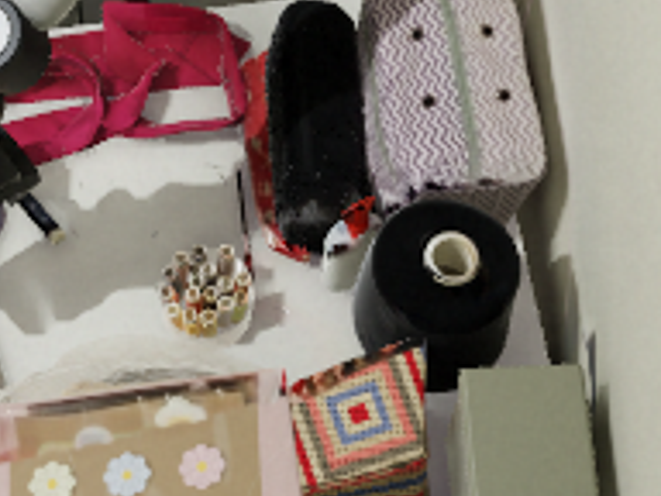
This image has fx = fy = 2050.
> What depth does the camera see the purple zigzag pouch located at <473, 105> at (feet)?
around 5.7 ft
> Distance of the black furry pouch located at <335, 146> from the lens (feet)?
around 5.7 ft
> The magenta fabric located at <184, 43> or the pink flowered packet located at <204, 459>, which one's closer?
the pink flowered packet
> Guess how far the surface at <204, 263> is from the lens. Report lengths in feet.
around 5.8 ft
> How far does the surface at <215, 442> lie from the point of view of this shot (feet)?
around 5.2 ft
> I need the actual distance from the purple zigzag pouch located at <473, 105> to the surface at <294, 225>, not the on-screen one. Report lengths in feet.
around 0.6 ft
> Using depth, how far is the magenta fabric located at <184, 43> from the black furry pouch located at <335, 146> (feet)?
around 0.7 ft
